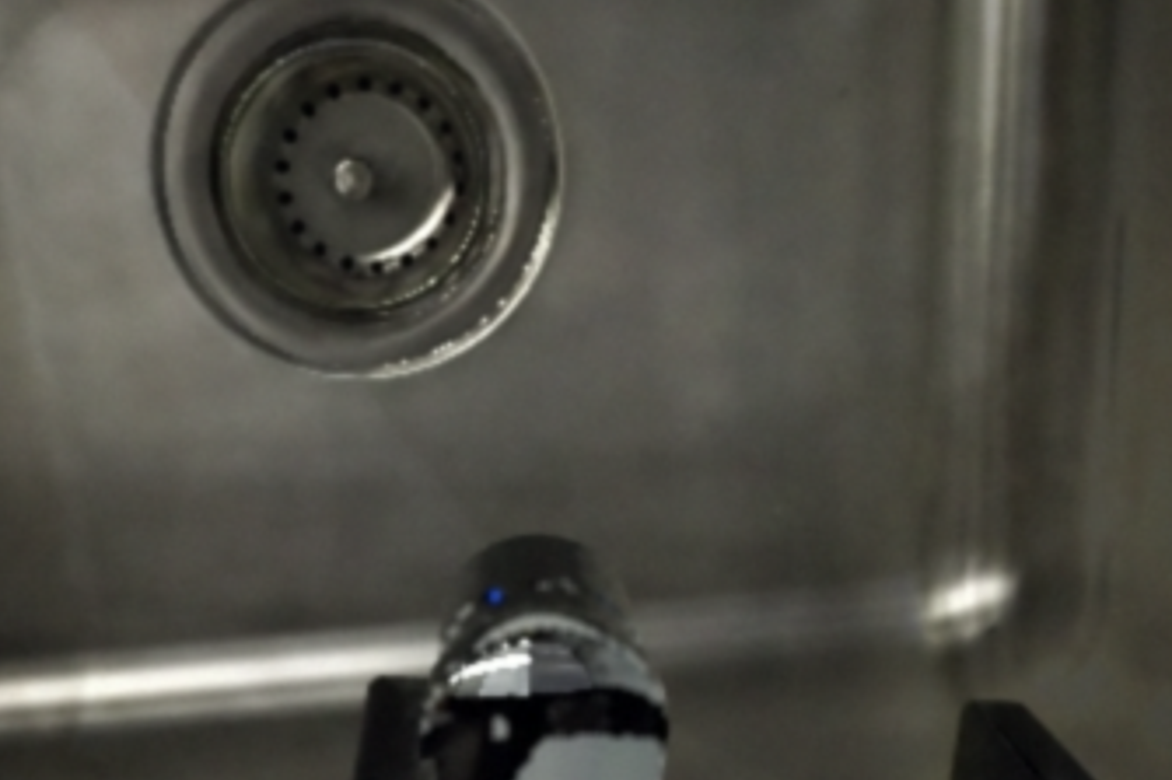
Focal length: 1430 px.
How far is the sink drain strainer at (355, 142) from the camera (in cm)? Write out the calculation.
Physical size ≈ 8.0 cm
Edges: (355, 35), (355, 314)
Size in pixels = 314 - 35 = 279 px
Depth = focal length × physical size / size in pixels = 1430 × 8.0 / 279 = 41.0 cm
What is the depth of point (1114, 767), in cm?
37.3
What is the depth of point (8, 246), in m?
0.42
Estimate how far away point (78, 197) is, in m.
0.41
